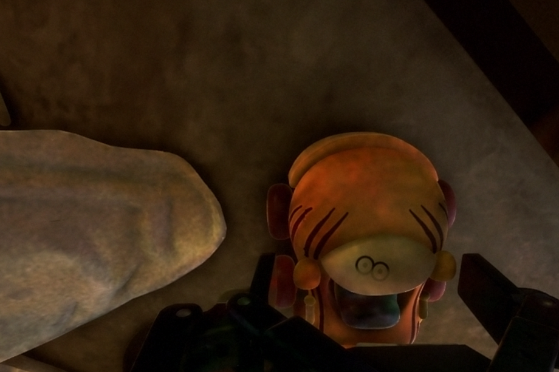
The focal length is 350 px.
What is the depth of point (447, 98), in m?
0.19
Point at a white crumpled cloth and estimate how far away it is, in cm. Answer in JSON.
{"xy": [43, 245], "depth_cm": 16.1}
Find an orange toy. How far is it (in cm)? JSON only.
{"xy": [339, 223], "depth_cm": 14.7}
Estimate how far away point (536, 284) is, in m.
0.23
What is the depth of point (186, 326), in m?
0.10
